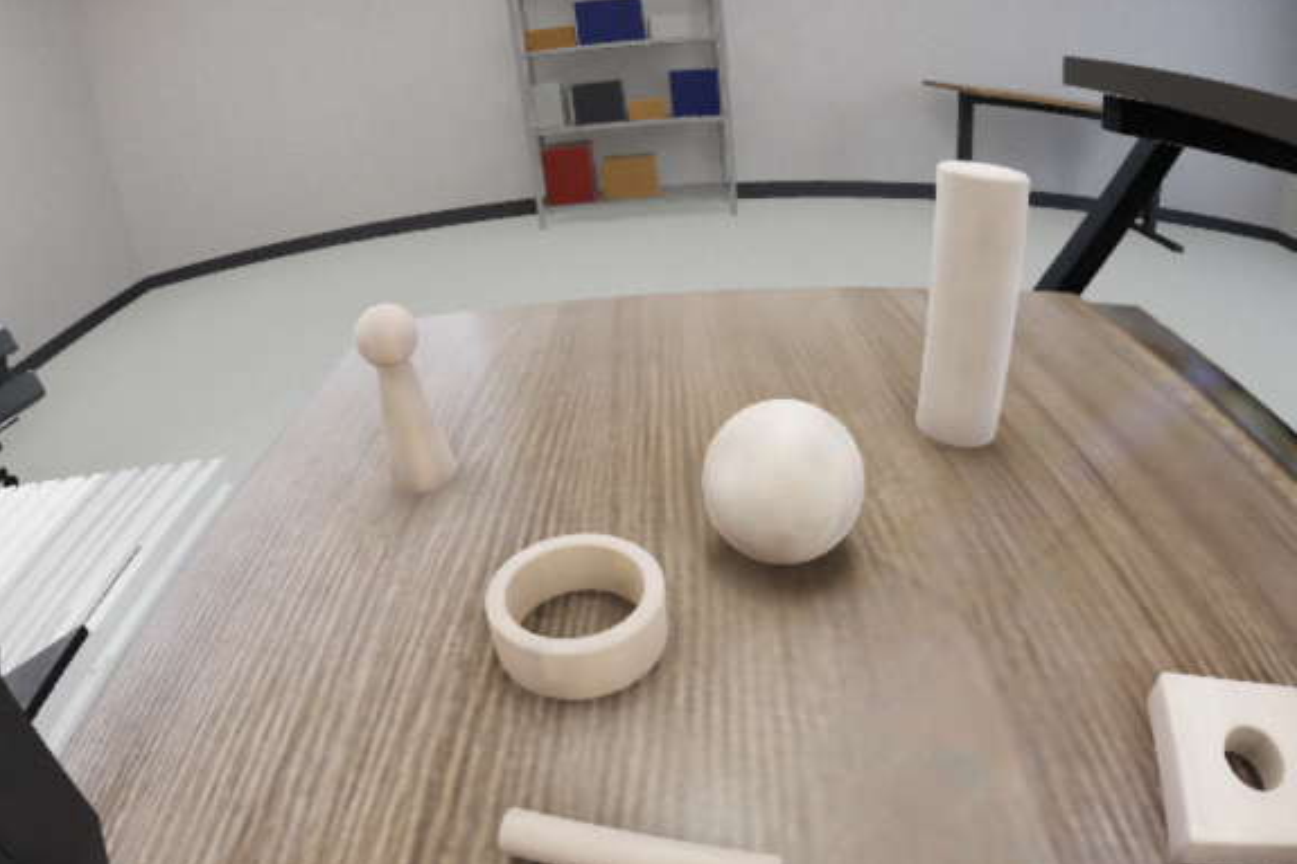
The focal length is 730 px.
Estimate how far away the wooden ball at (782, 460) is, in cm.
17.4
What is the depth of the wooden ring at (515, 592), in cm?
16.1
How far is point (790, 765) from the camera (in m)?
0.134
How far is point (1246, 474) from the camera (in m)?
0.184
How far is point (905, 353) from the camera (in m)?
0.278
